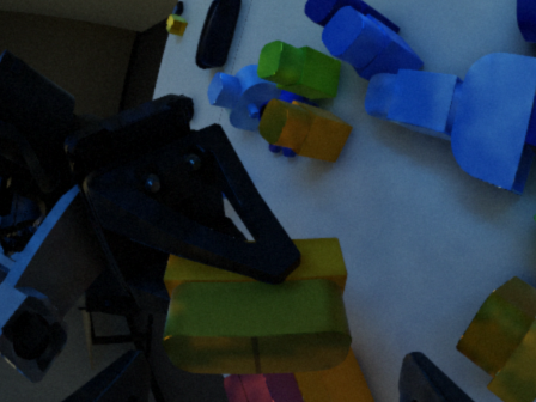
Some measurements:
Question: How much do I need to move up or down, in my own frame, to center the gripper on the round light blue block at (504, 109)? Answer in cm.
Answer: up 7.6 centimeters

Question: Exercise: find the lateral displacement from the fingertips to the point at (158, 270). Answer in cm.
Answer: left 5.7 centimeters

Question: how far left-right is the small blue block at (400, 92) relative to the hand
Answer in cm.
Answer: right 6.7 centimeters

